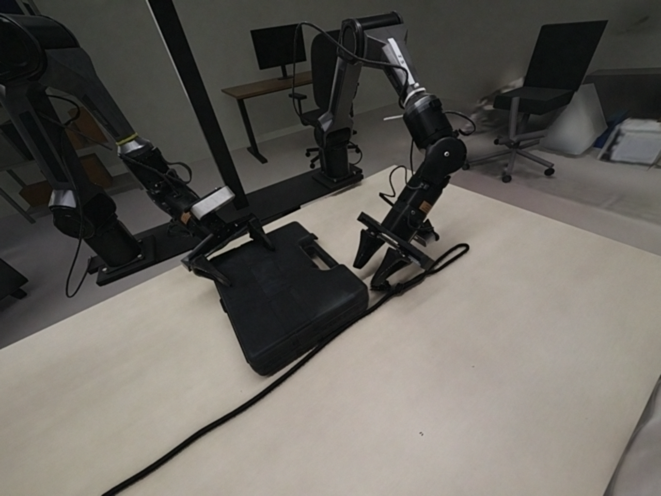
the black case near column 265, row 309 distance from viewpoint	16.1 in
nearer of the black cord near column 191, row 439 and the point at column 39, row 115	the black cord near column 191, row 439
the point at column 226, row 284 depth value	17.9 in
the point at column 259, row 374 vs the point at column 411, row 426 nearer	the point at column 411, row 426
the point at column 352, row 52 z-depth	17.3 in
